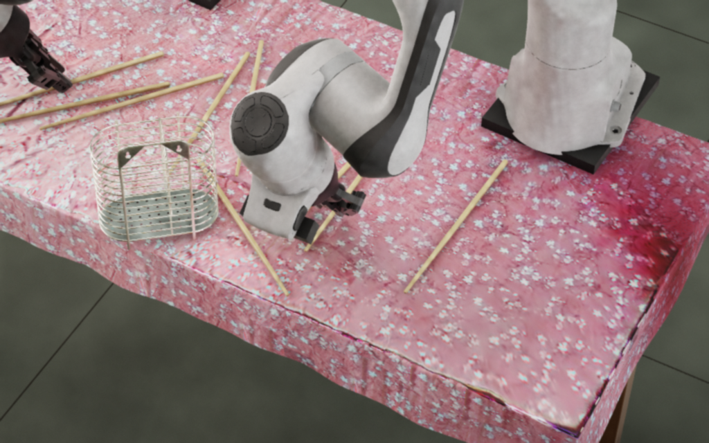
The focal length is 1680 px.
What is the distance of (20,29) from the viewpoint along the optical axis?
7.206 feet

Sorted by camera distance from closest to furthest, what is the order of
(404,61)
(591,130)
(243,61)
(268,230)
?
1. (404,61)
2. (268,230)
3. (591,130)
4. (243,61)

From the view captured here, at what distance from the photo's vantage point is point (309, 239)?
6.494 feet

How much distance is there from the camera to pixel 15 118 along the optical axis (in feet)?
7.49

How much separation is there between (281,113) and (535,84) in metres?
0.48

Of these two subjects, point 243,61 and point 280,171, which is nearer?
point 280,171

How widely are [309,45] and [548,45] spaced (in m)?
0.38

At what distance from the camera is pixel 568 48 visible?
2.11 meters

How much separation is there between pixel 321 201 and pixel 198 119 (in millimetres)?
204

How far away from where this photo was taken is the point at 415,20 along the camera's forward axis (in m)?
1.76

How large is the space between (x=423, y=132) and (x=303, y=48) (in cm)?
16.6

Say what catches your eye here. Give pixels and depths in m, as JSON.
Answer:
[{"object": "silver wire utensil holder", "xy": [181, 198], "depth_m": 2.183}, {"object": "wooden chopstick", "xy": [160, 55], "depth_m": 2.369}]

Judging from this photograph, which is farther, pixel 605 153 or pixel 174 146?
pixel 605 153

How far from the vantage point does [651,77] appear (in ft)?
7.63

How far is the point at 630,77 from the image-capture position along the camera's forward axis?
2.32 meters

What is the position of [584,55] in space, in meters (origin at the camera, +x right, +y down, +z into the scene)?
(0.291, -0.210, 2.123)

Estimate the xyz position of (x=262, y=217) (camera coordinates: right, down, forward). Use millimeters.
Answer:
(-108, -5, 1961)

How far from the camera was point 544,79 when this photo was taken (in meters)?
2.17
